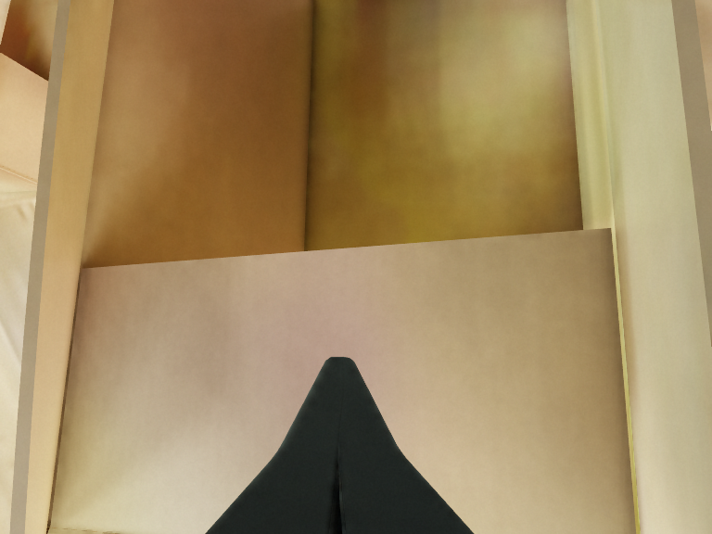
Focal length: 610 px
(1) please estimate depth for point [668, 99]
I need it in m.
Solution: About 0.143m
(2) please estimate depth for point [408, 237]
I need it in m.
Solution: About 0.656m
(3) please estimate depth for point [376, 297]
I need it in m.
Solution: About 0.303m
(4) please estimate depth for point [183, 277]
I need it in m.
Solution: About 0.343m
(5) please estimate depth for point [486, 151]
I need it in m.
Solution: About 0.650m
